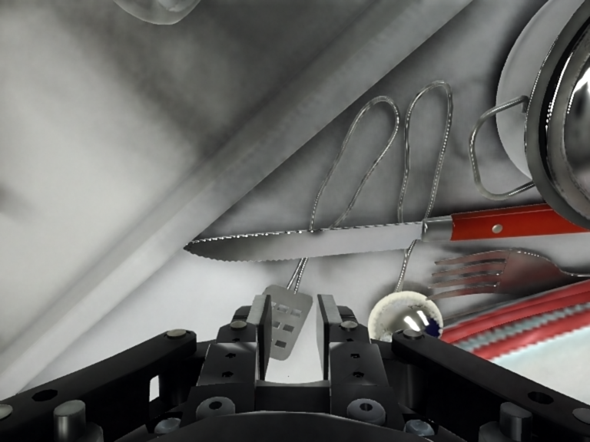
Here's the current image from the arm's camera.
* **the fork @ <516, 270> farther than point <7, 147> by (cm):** 2.8
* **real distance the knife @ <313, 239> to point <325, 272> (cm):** 2.5
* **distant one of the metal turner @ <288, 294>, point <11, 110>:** metal turner @ <288, 294>
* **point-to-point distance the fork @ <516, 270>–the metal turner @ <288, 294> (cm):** 11.5
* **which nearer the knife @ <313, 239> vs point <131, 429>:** point <131, 429>
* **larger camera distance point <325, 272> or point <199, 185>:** point <325, 272>
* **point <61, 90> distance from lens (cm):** 16.4
